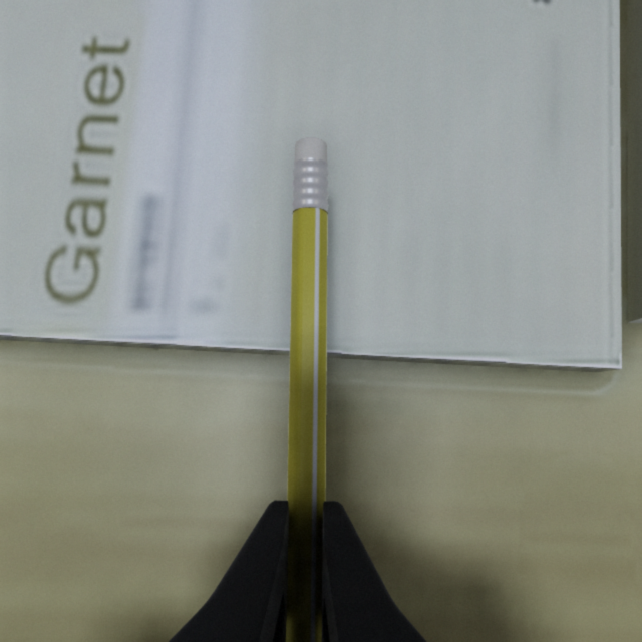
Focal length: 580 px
From the viewpoint of this photo, the spot at pixel (236, 126) is 155mm away.
The estimated depth of the spot at pixel (96, 525) from the camera is 153mm.
The spot at pixel (428, 274) has a depth from the camera of 149mm.
The distance between the lens and the spot at pixel (125, 76) is 157mm.
